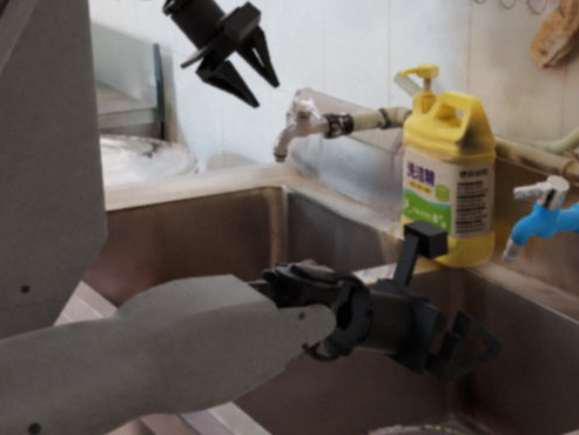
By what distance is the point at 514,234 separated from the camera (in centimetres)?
124.0

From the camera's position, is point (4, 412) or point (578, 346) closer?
point (4, 412)

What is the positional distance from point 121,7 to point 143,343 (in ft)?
6.189

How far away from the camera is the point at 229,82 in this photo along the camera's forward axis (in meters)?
1.588

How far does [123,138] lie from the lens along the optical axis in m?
2.373

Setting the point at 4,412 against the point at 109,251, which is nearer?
the point at 4,412

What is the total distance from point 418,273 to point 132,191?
1.855 ft

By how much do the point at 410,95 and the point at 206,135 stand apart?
82.8cm

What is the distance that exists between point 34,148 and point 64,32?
0.351 feet

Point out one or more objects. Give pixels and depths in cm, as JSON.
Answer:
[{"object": "silver tap handle", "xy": [553, 200], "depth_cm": 122.9}, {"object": "yellow dish soap jug", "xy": [436, 158], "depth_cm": 157.6}]

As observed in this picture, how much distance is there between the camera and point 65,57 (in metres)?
1.133

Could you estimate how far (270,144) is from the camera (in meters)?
2.283

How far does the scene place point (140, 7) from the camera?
271.2 centimetres

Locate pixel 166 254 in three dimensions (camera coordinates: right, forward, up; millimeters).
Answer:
(-195, 1981, -59)

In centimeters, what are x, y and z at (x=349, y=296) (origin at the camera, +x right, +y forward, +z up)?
(5.7, 116.5, -7.5)

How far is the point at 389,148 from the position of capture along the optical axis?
1.841 metres

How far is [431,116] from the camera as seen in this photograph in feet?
5.283
